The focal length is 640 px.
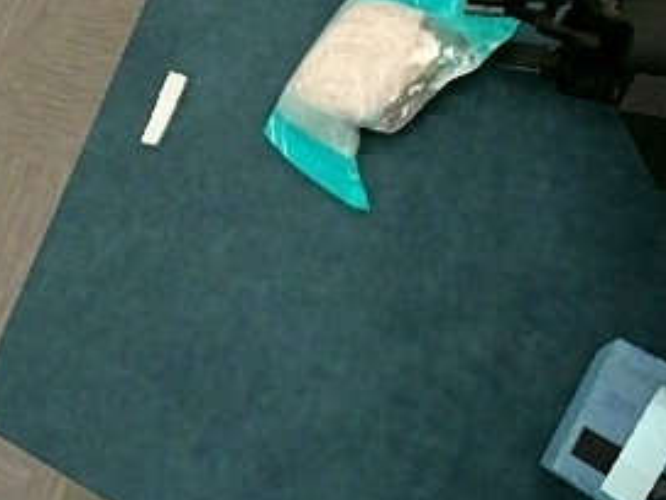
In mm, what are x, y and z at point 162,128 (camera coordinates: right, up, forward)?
(-170, 120, 594)

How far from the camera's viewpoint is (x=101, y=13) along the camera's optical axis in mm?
1556

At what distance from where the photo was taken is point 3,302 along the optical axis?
1.409m

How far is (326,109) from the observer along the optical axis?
54.3 centimetres

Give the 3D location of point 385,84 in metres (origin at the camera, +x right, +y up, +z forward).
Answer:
(0.037, 0.141, 0.530)

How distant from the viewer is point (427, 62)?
1.728 feet

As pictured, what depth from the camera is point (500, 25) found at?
53.4 cm

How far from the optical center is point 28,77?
1548 mm

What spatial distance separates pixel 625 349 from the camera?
0.438 meters

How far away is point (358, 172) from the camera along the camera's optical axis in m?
0.555

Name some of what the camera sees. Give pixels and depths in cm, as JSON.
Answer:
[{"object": "blue box", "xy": [601, 412], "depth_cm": 43.3}]
